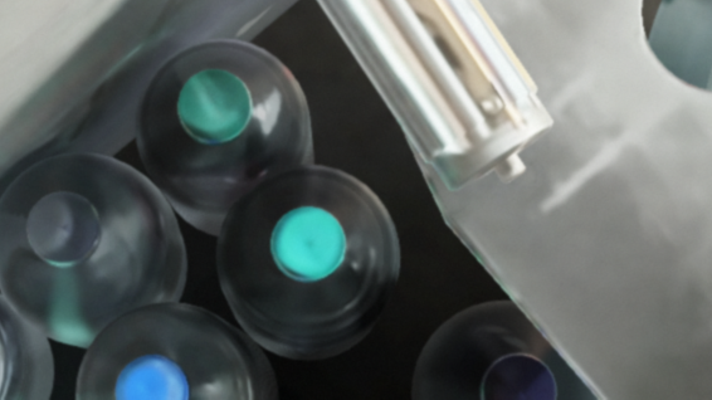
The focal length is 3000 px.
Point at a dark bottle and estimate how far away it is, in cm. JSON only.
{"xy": [317, 300], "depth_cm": 123.4}
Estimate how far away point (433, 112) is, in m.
1.09
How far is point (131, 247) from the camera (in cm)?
127.3
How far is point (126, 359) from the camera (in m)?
1.23
